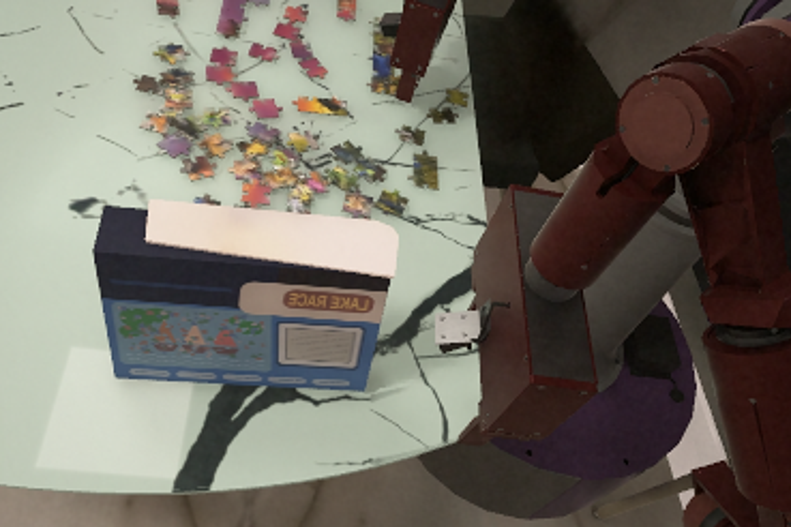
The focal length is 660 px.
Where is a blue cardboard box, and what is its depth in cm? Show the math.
Pixel: (271, 315)
Edge pixels: (99, 286), (385, 303)
Size in pixels = √((385 − 99)² + (303 − 286)²) = 287 px
Actual size ≈ 21.5 cm
Depth = focal length × actual size ÷ size in pixels = 660 × 21.5 ÷ 287 = 49.4 cm
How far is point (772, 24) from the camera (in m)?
0.344
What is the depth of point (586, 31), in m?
1.204
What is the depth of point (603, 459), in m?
1.158
